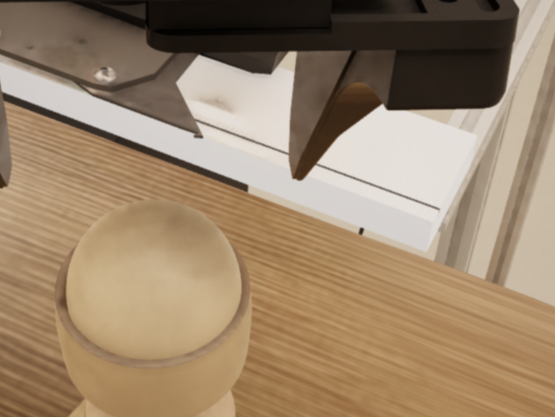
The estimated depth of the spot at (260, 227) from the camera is 464 mm.
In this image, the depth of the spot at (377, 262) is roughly 454 mm.
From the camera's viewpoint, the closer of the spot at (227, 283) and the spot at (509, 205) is the spot at (227, 283).
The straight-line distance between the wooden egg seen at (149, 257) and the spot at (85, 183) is 230 mm.
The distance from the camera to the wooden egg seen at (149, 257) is 253 mm.
